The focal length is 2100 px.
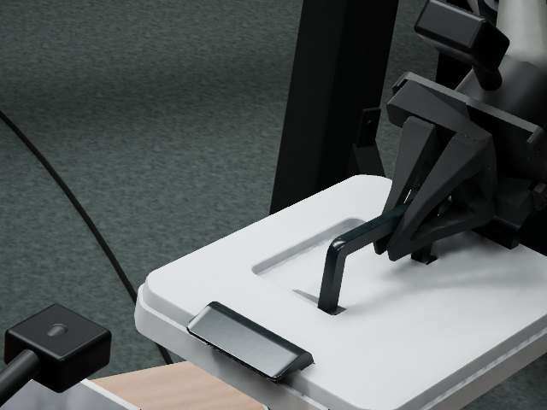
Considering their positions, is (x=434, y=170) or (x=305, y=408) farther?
(x=434, y=170)

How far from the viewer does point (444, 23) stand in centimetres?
118.3

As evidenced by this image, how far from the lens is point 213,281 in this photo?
119.7 centimetres

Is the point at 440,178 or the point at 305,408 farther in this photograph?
the point at 440,178

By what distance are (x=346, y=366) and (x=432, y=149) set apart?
0.544ft

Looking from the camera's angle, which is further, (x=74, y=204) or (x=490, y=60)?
(x=74, y=204)

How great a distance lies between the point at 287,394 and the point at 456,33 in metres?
0.225

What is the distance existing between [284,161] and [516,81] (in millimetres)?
1287

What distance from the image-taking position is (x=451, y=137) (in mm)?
1233

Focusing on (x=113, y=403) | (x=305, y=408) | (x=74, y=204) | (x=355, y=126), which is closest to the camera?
(x=305, y=408)

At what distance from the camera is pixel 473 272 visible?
49.50 inches

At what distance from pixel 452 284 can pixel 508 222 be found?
7.5 centimetres

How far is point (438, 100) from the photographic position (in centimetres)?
124.7

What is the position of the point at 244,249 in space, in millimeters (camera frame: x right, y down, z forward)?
(-17, 26, 1236)

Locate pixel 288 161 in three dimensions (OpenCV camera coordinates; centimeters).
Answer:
(1.8, -5.3, 252.4)

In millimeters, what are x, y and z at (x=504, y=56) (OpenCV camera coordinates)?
(139, -89, 1264)

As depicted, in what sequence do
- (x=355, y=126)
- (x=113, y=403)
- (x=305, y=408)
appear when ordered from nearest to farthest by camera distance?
(x=305, y=408) → (x=113, y=403) → (x=355, y=126)

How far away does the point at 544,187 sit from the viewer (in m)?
1.248

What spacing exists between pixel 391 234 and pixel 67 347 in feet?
0.777

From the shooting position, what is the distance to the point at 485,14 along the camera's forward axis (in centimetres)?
130.1

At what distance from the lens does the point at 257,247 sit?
1241mm

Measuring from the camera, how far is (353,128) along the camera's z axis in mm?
2469
